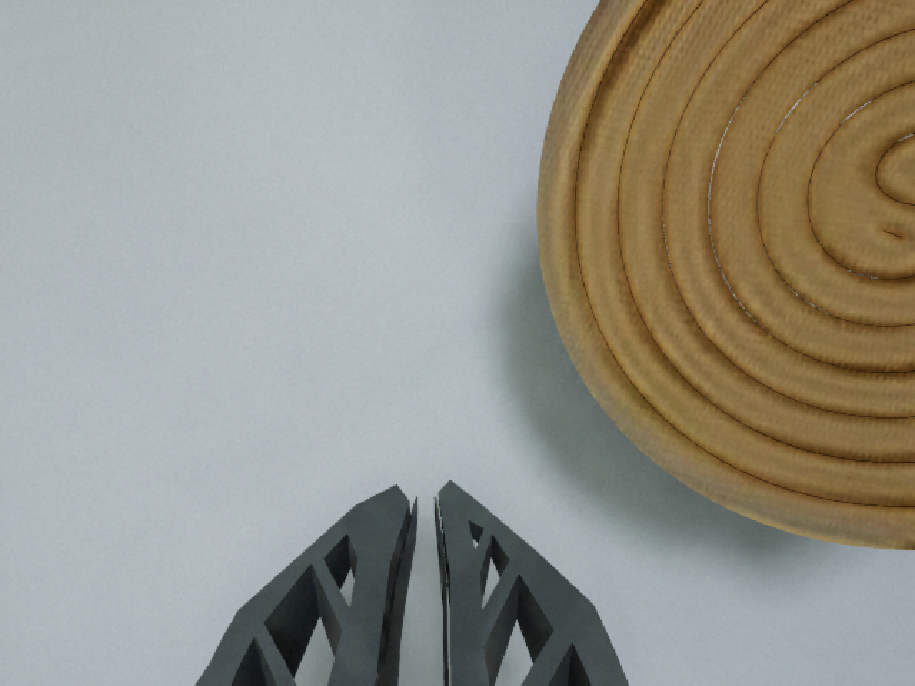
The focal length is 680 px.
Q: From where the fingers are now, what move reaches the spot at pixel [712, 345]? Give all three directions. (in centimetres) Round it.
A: right by 5 cm, then up by 3 cm, then forward by 1 cm
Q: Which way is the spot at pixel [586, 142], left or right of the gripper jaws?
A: right
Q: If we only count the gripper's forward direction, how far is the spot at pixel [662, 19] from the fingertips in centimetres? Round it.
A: approx. 3 cm
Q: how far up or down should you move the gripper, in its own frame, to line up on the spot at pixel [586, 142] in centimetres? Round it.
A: up by 6 cm
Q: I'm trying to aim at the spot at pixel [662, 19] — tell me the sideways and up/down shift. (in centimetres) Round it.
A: right by 4 cm, then up by 8 cm
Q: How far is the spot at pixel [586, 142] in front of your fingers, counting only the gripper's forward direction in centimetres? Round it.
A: approx. 3 cm
